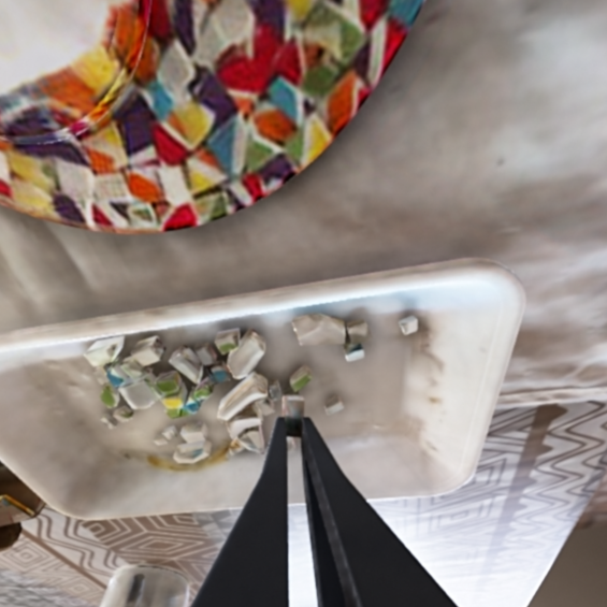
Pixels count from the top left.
Estimate the extra distance from the camera to the spot at (485,29) compared with the spot at (201,27). I need it in inches.
1
Please compare the spot at (295,70) and the spot at (233,491) and say which is nearer to the camera.
spot at (295,70)
Which of the spot at (537,119) and the spot at (290,491) is at the front, depth-wise?
spot at (537,119)
Give the depth of the spot at (12,569) relative to the camera. I need it in inches.
11
How much is the distance from the spot at (233,491) to the spot at (537,119) (inches)?
9
